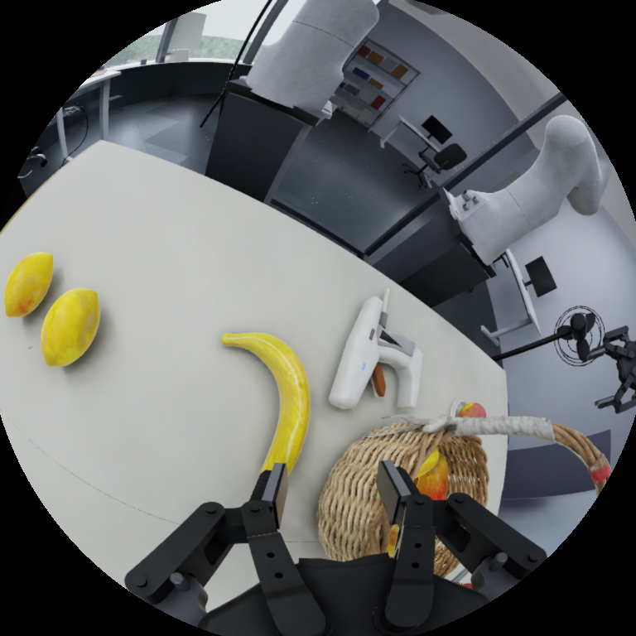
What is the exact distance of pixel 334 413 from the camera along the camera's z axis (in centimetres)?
23.9

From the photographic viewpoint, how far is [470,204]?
38.6 cm

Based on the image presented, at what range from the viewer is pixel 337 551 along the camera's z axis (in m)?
0.134

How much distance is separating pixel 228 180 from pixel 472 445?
57.4 centimetres

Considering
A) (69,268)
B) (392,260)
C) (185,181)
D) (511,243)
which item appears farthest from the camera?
(392,260)

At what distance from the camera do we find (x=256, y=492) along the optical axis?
0.287ft

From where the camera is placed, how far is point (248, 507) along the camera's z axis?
0.229ft

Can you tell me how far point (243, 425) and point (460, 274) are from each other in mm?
516

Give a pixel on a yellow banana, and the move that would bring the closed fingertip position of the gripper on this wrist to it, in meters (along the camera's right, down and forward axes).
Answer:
(291, 418), offset (-0.032, -0.007, 0.073)

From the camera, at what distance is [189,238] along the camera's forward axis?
8.87 inches

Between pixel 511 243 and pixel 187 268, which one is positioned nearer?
pixel 187 268

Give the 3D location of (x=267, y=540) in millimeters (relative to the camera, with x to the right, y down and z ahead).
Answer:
(-17, 75, 50)

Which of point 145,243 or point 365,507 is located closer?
point 365,507

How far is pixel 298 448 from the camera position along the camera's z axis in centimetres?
17.5

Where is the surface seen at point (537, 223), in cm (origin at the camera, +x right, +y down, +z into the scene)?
(44.2, -19.0, 27.9)

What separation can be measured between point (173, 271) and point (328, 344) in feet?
0.636

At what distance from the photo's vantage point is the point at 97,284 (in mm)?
154

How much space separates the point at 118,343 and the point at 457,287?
63.2 centimetres
